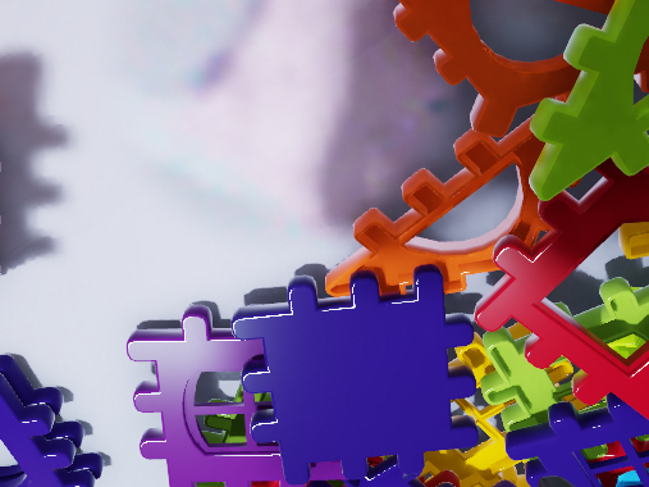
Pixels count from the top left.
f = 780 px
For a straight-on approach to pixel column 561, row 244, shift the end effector 0.049 metres right and 0.015 metres up.
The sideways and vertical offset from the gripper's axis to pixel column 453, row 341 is 0.030 metres right and 0.013 metres down.
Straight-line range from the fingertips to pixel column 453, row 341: 0.076 metres.
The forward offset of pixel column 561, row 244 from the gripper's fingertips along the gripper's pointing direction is 0.060 metres.
